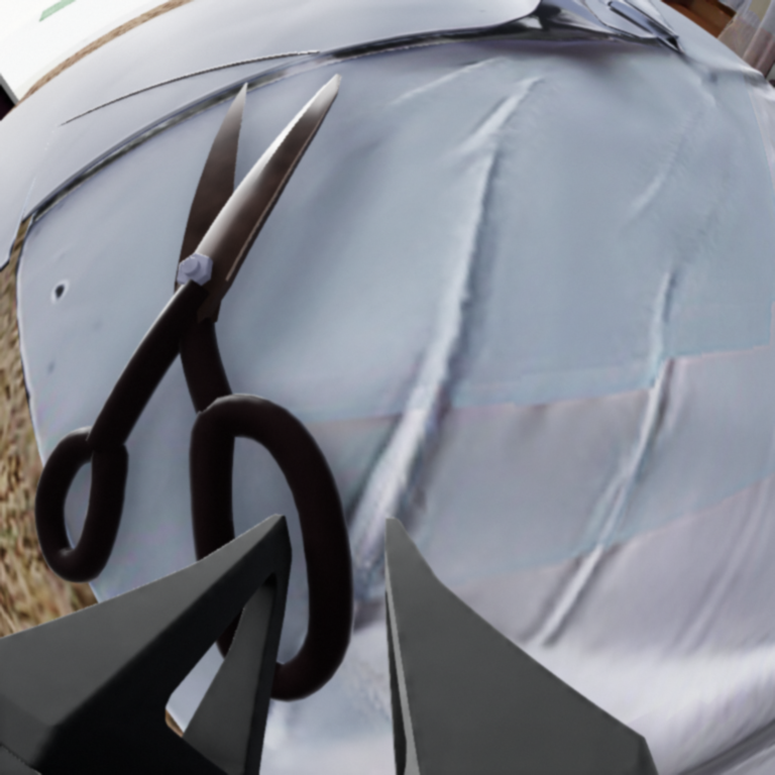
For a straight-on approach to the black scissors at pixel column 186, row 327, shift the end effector 0.048 metres to the left and 0.048 metres up.
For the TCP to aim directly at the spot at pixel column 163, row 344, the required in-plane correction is 0.054 metres to the left and 0.044 metres up.
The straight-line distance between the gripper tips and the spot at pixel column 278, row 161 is 0.127 metres.
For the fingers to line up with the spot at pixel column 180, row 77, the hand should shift 0.111 metres to the left.
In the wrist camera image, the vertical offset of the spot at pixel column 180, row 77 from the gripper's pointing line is 0.189 metres up.
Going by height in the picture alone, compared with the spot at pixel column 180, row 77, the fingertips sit lower.
